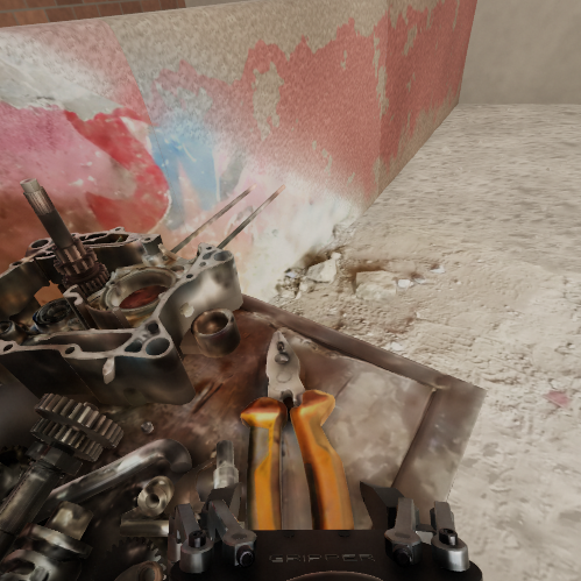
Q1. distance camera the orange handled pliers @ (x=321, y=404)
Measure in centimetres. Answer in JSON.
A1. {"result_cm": 24.2}

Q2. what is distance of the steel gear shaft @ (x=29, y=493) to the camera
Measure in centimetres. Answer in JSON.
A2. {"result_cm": 19.0}

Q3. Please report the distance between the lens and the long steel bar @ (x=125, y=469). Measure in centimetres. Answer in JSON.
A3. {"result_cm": 21.7}

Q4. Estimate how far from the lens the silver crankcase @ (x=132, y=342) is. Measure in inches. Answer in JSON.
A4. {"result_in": 9.7}

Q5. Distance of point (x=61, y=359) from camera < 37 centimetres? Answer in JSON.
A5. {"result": true}

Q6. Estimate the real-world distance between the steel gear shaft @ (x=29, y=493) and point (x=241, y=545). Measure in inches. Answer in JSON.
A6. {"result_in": 7.1}

